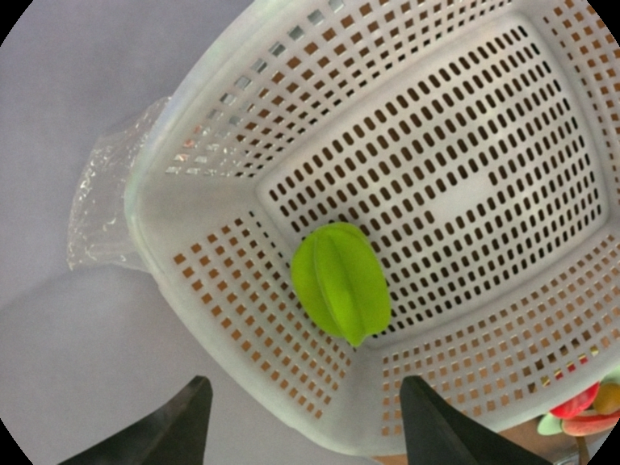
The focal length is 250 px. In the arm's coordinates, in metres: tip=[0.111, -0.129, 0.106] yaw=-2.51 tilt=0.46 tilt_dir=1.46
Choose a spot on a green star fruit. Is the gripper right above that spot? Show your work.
Green star fruit: at (349, 303)
Spot straight below the gripper: (344, 309)
Gap right in the image ≈ 0.002 m
Gap up in the image ≈ 0.001 m
Image right, in the arm's axes = (cos(yaw), sin(yaw)) = (cos(-2.51), sin(-2.51)) = (-0.807, -0.590)
Image up, in the arm's axes = (-sin(yaw), cos(yaw)) = (0.590, -0.807)
Move = gap right * image right + gap up * image up = 0.002 * (-0.807, -0.590) + 0.001 * (0.590, -0.807) = (-0.001, -0.002) m
New position = tip + move = (0.111, -0.129) + (-0.001, -0.002) = (0.110, -0.131) m
Length of the move = sqrt((-0.001)^2 + (-0.002)^2) = 0.002 m
Lined up (within 0.02 m)? 0.002 < 0.02, so yes
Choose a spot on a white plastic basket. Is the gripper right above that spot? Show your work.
White plastic basket: at (177, 215)
Spot straight below the gripper: (344, 309)
Gap right in the image ≈ -0.109 m
Gap up in the image ≈ 0.058 m
Image right, in the arm's axes = (cos(yaw), sin(yaw)) = (cos(-2.51), sin(-2.51)) = (-0.807, -0.590)
Image up, in the arm's axes = (-sin(yaw), cos(yaw)) = (0.590, -0.807)
Move = gap right * image right + gap up * image up = -0.109 * (-0.807, -0.590) + 0.058 * (0.590, -0.807) = (0.122, 0.018) m
New position = tip + move = (0.111, -0.129) + (0.122, 0.018) = (0.233, -0.111) m
Length of the move = sqrt(0.122^2 + 0.018^2) = 0.123 m
Lined up (within 0.02 m)? 0.123 >= 0.02, so no
